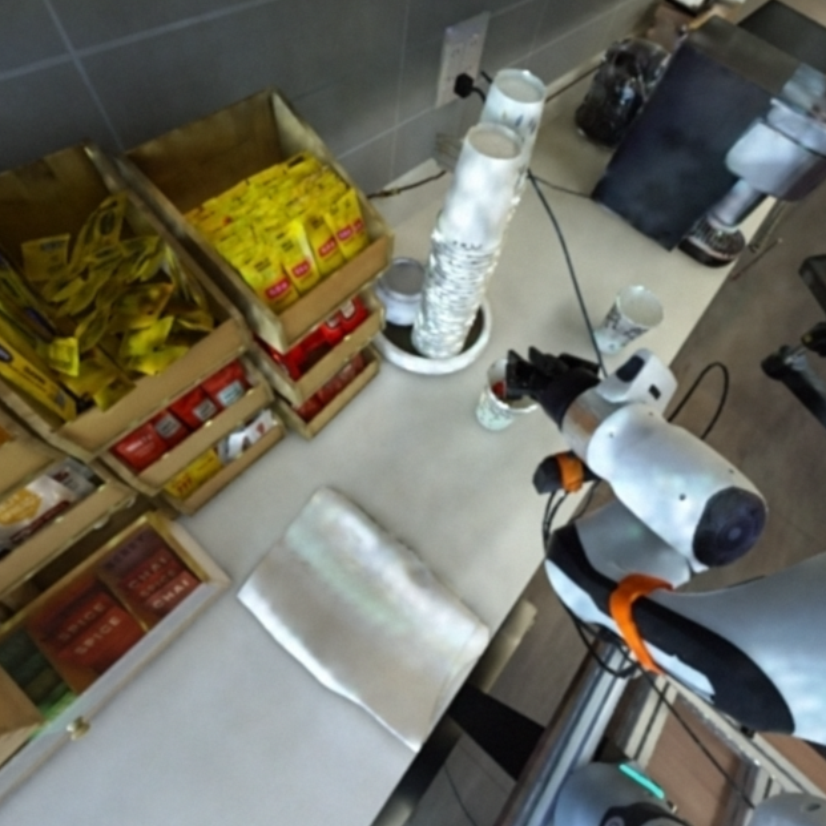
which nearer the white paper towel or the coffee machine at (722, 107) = The white paper towel
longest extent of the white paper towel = 28.8 cm
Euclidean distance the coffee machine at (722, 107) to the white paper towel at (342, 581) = 100.9 cm
